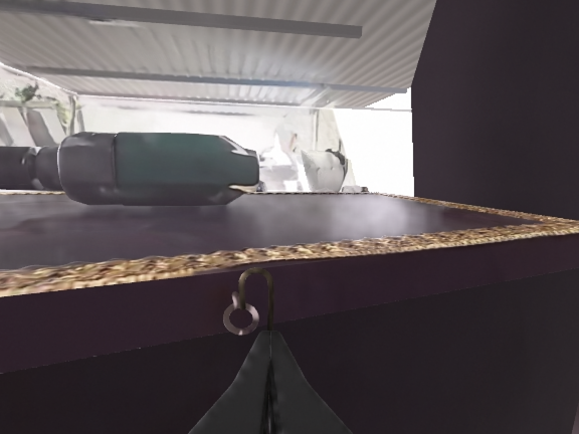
> Given 400 millimeters, is the power drill at column 112, row 163 nearer the camera than that?
yes
> Which is the more faraway one, the thin metal hook at column 270, row 295 or point column 573, row 254?
point column 573, row 254
> Kindly provide the distance between the thin metal hook at column 270, row 295 and point column 573, row 254. I need it in millimetres. Number only.
211
> Range to point column 322, row 231, in millimetres? Number only.
182
> Tell me the distance from the viewpoint to point column 367, row 214. I need it in millimetres. Number only.
254
> Tell me the distance between the camera and point column 3, row 205. I need it in millimetres. Number only.
263
> Of point column 26, row 186 and point column 401, row 284, which lies nearer to the camera?
point column 401, row 284
> distance from camera to point column 67, row 174, in millimetres? Number only.
239
